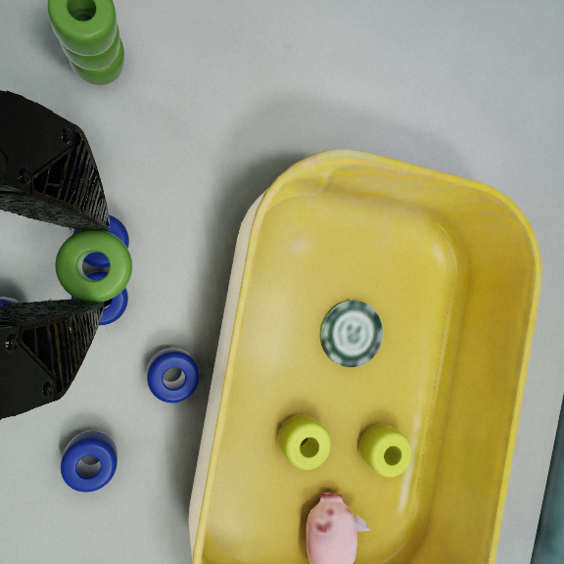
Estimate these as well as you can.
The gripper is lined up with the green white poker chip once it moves 10.6 cm to the right and 4.6 cm down.
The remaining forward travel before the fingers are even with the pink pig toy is 9.4 cm.
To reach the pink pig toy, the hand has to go right.
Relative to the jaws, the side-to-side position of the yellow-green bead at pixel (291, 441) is 7.3 cm to the right.
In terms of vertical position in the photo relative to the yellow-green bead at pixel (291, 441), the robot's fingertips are further up.
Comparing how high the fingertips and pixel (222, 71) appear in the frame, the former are lower.
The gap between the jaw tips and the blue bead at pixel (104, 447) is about 10.8 cm.
